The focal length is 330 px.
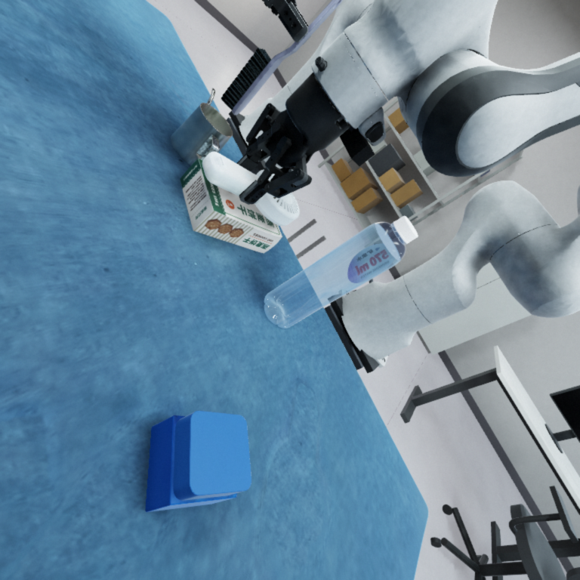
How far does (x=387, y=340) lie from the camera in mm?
650

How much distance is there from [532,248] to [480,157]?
270 mm

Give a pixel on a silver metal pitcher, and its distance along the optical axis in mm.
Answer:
(205, 132), 502 mm

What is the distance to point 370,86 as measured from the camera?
1.143 ft

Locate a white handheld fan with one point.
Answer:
(223, 173)

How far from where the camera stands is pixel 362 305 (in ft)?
2.174

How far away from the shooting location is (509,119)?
0.296m

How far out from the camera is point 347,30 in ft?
1.133

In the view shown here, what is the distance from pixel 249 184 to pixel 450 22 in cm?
27.7

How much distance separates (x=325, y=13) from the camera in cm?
41.4

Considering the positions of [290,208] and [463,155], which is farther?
[290,208]

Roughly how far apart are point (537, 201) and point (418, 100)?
331mm

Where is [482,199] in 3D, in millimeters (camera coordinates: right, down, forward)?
(334, -157, 571)

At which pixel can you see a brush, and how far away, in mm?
(236, 97), 484 mm

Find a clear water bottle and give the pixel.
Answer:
(374,243)

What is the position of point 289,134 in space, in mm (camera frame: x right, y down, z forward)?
(0, -199, 418)

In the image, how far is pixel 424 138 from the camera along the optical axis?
333 mm

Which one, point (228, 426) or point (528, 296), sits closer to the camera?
point (228, 426)

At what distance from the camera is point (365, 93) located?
1.159 ft

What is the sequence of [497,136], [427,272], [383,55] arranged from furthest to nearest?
[427,272] → [383,55] → [497,136]

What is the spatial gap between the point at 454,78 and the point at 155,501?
44.3 cm

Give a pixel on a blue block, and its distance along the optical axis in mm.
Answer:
[214,446], 257 mm
